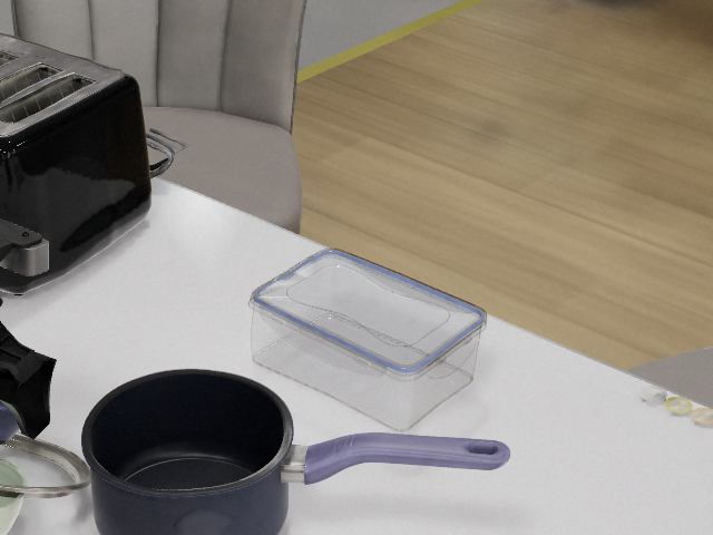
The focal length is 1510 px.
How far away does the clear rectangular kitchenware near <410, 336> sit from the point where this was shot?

1.33 m

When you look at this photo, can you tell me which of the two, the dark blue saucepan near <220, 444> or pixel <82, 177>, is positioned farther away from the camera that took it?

pixel <82, 177>

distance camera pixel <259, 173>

2.36 m

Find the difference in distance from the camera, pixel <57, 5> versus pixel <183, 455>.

1.17 m

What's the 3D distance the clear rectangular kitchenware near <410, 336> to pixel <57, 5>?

1.33 m

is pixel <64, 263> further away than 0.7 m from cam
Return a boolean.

true

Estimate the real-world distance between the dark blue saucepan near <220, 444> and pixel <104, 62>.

1.38 m

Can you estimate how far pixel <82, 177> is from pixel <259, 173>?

0.85 m

